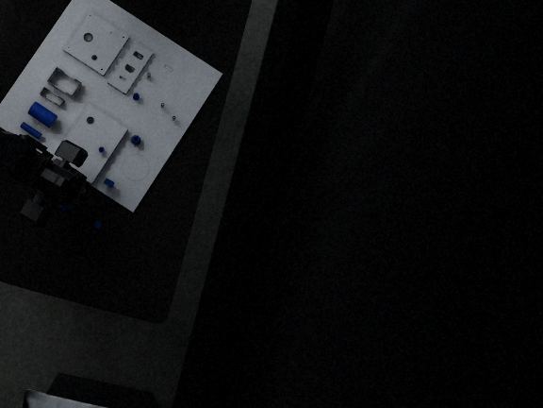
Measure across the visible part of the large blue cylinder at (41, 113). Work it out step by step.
Actual size ≈ 6.2 cm
Edges: (30, 106), (54, 122)
Size in the image = sqrt((54 - 30)^2 + (122 - 106)^2) = 29 px
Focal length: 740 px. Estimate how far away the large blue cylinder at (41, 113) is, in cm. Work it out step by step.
Distance from the camera = focal length * actual size / size in the image = 740 * 6.2 / 29 = 158.2 cm
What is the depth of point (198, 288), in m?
2.56
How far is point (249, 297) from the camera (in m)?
2.54
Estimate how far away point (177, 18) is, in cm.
173.6
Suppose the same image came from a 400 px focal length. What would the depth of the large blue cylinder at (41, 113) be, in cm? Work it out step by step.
Distance from the camera = focal length * actual size / size in the image = 400 * 6.2 / 29 = 85.5 cm
